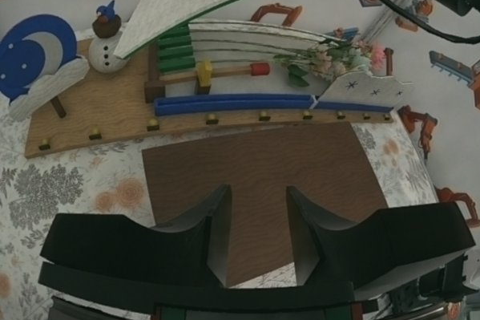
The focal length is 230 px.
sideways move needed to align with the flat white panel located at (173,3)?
53 millimetres to the left.
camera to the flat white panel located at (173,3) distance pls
109 millimetres.
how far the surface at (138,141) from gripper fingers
267 millimetres.
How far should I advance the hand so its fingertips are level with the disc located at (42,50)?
149 millimetres.
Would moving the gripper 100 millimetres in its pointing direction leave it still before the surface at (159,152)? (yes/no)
No.
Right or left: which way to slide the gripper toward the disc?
Left.
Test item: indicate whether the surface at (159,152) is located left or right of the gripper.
Left.
